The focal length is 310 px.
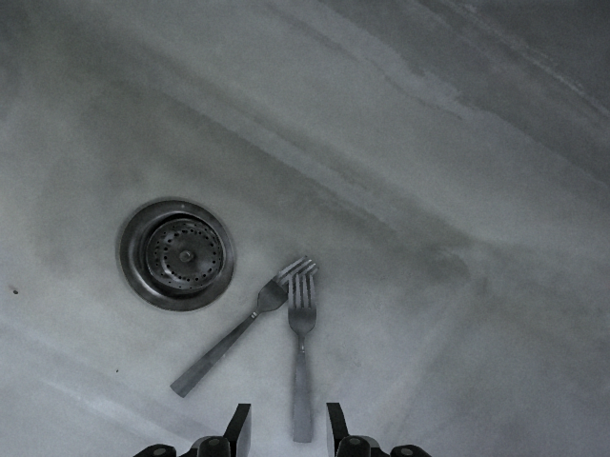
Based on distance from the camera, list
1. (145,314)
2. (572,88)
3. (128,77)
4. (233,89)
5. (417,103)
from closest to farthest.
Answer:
(572,88), (417,103), (233,89), (128,77), (145,314)

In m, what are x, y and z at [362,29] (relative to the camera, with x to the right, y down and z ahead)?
(0.019, -0.067, 0.105)

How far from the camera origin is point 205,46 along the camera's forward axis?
190mm

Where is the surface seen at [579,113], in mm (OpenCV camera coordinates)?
(88, -37, 100)

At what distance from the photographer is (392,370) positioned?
0.30 m

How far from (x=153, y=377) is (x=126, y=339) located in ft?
0.16

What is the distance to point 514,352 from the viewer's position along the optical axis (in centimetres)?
22.2

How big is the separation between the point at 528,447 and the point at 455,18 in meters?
0.23

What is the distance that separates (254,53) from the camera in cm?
16.2

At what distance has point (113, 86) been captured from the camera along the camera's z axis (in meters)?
0.28

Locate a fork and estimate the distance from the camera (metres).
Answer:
(301, 429), 0.323 metres

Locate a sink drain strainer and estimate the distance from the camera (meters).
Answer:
(193, 261), 0.345 meters

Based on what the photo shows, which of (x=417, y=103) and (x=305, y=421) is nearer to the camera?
(x=417, y=103)

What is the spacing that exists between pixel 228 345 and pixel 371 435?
16.1 centimetres

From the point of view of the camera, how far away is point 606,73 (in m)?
0.10

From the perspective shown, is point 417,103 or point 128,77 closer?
point 417,103

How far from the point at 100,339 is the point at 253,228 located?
0.635ft

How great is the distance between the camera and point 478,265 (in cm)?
27.4

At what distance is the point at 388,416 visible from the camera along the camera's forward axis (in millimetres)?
291
